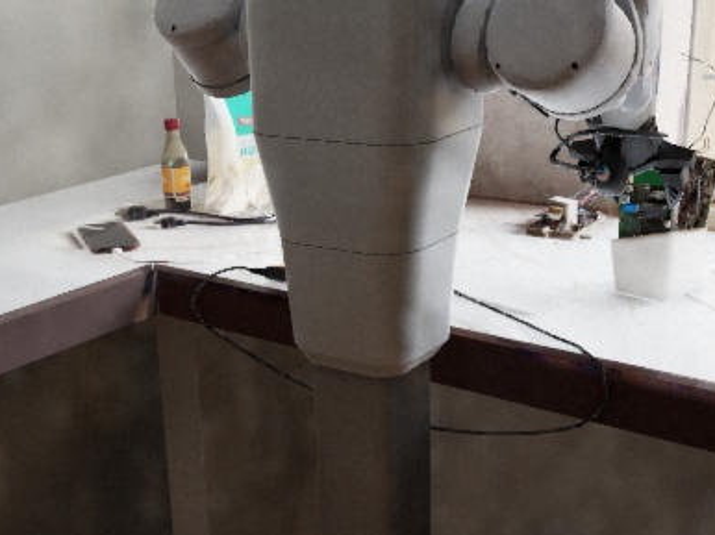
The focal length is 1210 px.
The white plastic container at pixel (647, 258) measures 0.12 m across.
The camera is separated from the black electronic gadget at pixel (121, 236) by 1.94 m.
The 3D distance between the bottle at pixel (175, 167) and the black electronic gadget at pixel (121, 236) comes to 0.20 m.
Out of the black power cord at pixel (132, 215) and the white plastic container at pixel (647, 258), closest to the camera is the white plastic container.
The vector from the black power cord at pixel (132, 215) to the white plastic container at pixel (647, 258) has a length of 0.89 m.
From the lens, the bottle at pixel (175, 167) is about 2.08 m away.
